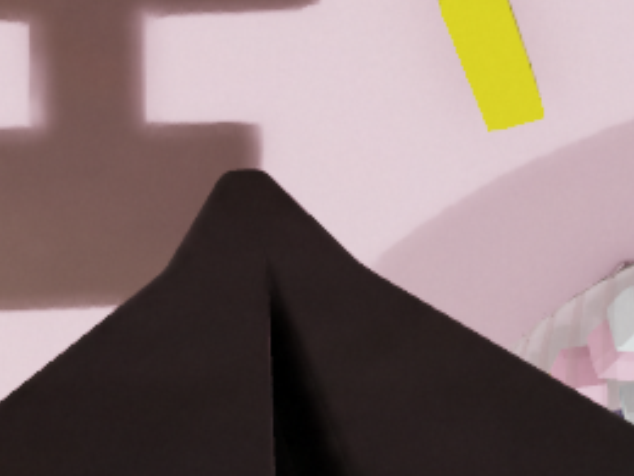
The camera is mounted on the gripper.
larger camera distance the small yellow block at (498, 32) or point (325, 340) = small yellow block at (498, 32)
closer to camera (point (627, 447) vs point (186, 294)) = point (627, 447)
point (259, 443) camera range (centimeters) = 8
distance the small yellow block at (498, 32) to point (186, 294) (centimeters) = 9
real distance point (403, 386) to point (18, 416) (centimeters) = 2
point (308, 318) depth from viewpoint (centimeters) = 9
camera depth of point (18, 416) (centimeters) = 8
